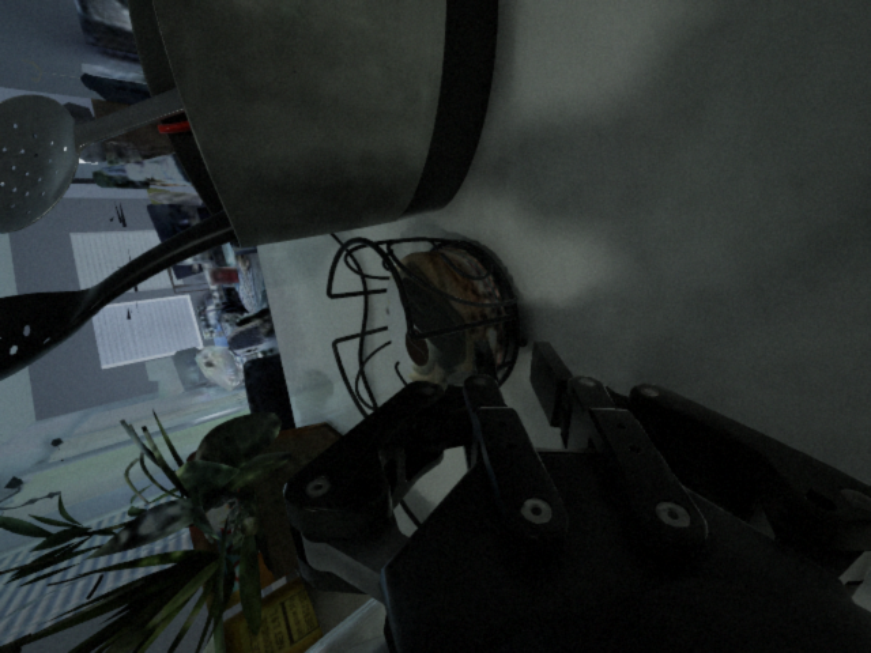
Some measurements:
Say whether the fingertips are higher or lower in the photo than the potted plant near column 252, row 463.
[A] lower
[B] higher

[B] higher

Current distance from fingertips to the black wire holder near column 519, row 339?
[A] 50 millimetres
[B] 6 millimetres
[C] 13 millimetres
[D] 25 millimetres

[A] 50 millimetres

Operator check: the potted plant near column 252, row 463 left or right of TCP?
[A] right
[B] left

[B] left

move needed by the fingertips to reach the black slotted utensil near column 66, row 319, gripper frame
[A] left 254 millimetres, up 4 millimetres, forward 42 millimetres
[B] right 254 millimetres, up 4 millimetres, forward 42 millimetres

[A] left 254 millimetres, up 4 millimetres, forward 42 millimetres

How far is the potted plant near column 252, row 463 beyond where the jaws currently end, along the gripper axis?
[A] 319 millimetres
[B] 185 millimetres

[B] 185 millimetres

